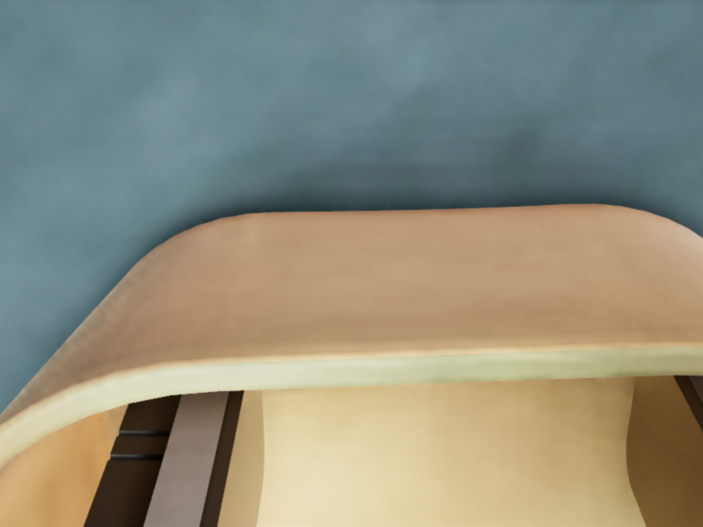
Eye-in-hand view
(1) Estimate the camera's range to the point at (173, 510). Answer in millimeters.
Solution: around 93 millimetres
(2) Estimate the camera's range to the point at (408, 124). Answer in millimeters.
Solution: around 136 millimetres
(3) Estimate the camera's range to the point at (277, 120). Answer in millimeters.
Solution: around 136 millimetres
